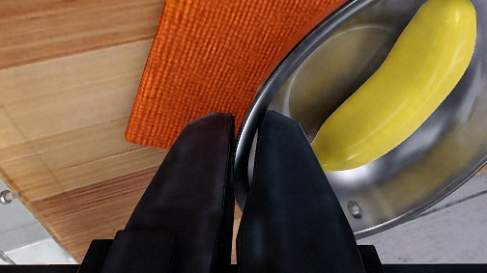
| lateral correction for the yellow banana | right 5.1 centimeters |
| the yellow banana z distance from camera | 8.4 centimeters |
